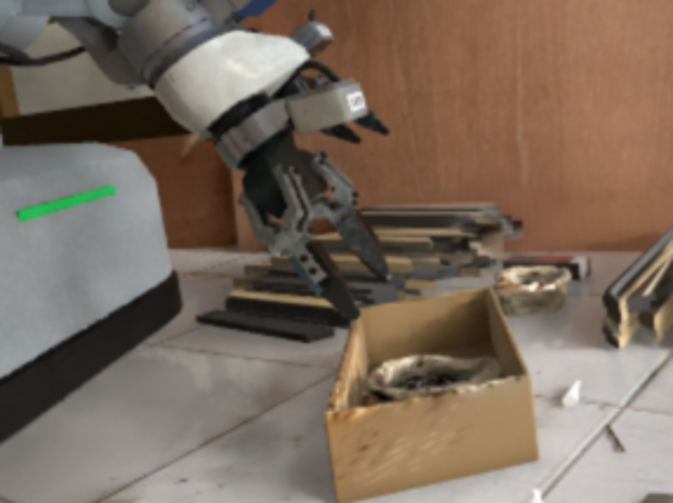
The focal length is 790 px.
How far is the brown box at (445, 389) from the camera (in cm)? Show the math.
Real size: about 14.2 cm
Edges: (324, 410), (528, 375)
Size in pixels = sqrt((528 - 324)^2 + (410 - 375)^2) = 207 px
Depth = focal length * real size / size in pixels = 790 * 14.2 / 207 = 54.2 cm
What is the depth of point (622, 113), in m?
1.14
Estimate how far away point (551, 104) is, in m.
1.19
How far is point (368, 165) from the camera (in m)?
1.36
